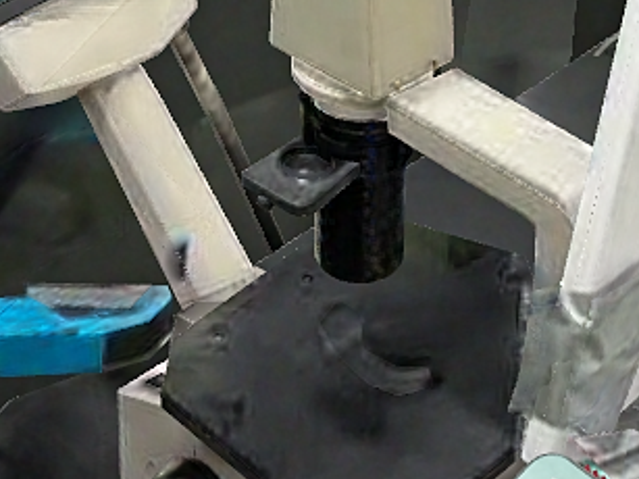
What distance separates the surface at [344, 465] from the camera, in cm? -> About 95.4 cm
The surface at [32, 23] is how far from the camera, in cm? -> About 102.7 cm
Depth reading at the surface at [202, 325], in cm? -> About 103.1 cm
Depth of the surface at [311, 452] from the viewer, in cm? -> About 96.0 cm
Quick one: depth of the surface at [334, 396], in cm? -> About 99.1 cm
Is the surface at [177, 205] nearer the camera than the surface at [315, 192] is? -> No
